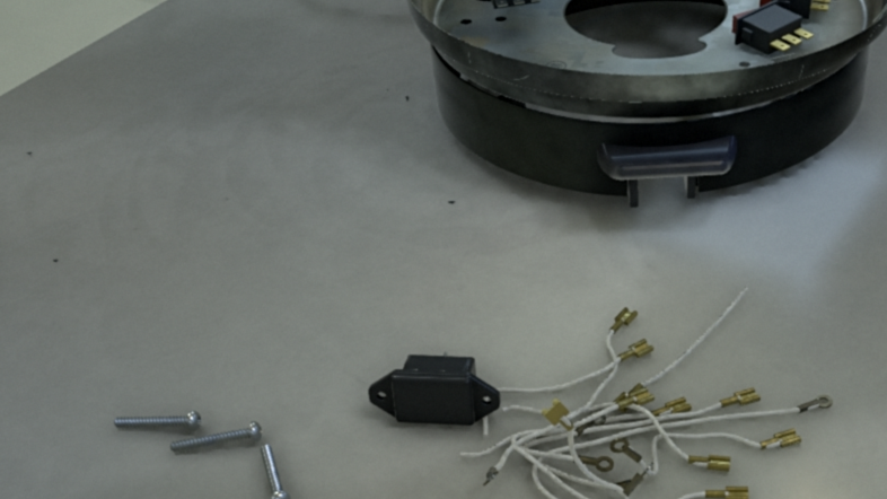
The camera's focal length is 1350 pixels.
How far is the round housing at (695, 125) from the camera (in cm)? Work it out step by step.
Actual size: about 19.0 cm
Endpoints: (445, 124), (848, 126)
Size in pixels = sqrt((848 - 445)^2 + (126 - 124)^2) = 403 px
Distance from the camera = focal length * actual size / size in pixels = 1350 * 19.0 / 403 = 63.6 cm
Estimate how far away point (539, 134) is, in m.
0.604
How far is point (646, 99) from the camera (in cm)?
56.7
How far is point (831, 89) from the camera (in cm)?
61.5
